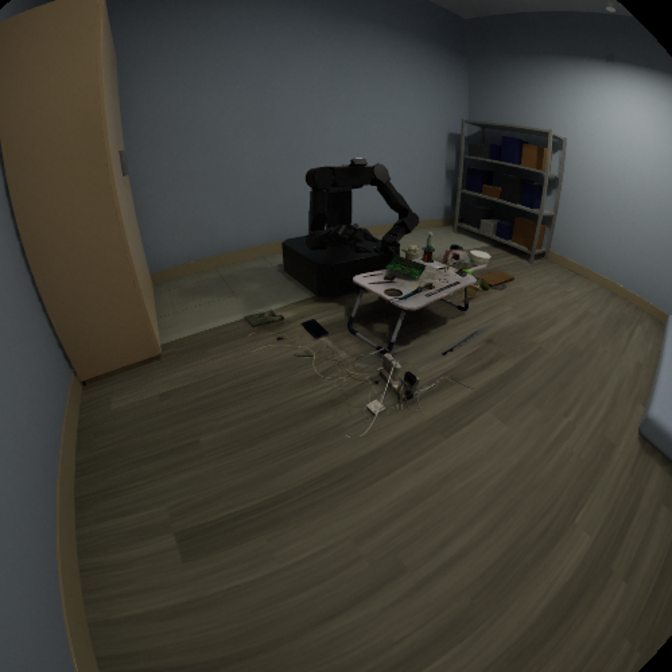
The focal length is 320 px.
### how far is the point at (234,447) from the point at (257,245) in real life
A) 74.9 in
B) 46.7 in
A

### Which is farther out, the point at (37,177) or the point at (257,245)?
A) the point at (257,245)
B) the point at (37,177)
A

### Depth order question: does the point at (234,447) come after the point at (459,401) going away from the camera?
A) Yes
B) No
B

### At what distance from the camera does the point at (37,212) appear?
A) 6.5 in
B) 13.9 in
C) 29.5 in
C

